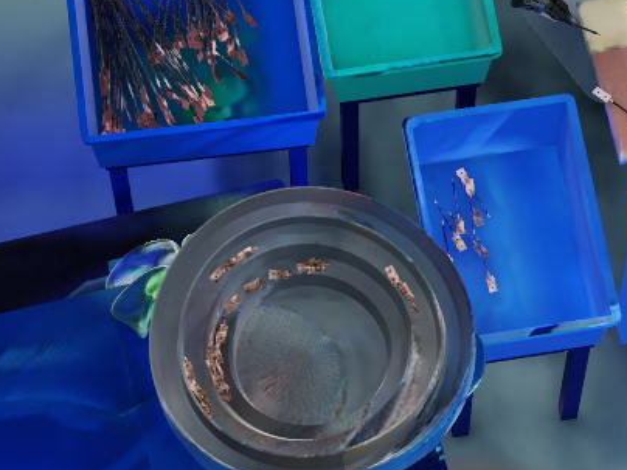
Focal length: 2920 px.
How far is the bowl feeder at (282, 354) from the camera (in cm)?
447.9
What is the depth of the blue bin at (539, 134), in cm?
502.4
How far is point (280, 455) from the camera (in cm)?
434.6
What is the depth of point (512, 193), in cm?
511.8
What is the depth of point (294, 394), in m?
4.473
